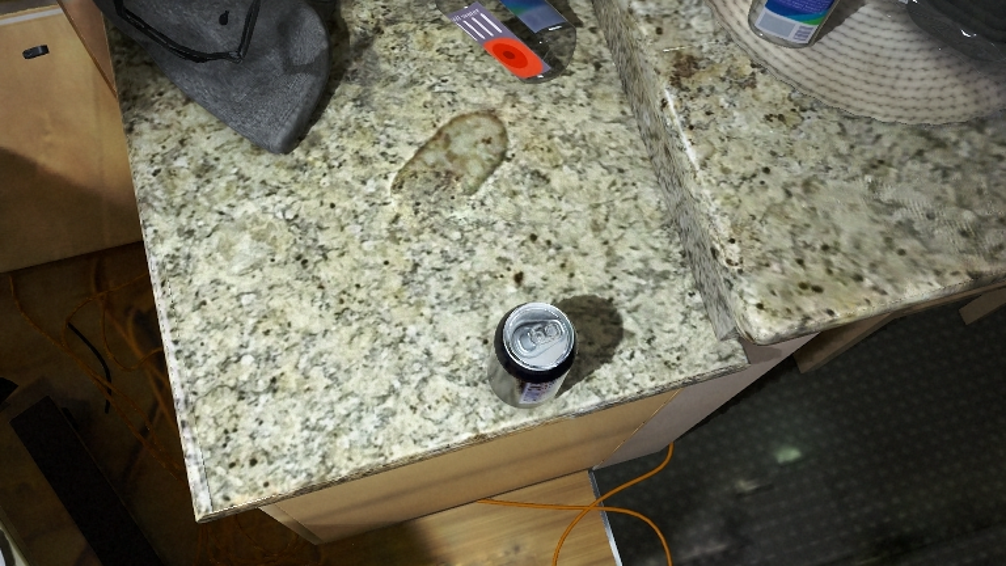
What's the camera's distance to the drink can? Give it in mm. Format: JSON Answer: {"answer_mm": 754}
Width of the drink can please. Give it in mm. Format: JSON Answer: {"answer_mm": 63}
